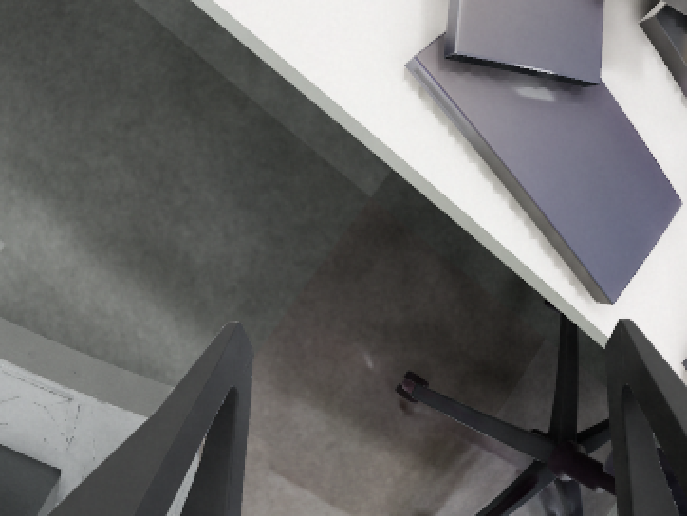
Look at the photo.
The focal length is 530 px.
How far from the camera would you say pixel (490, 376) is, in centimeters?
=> roughly 107.9 cm
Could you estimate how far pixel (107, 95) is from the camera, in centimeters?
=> roughly 89.1 cm
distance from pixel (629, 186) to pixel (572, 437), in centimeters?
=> roughly 81.1 cm
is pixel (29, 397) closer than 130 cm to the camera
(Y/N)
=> Y
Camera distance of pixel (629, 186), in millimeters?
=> roughly 293 mm
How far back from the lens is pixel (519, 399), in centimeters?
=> roughly 109.8 cm
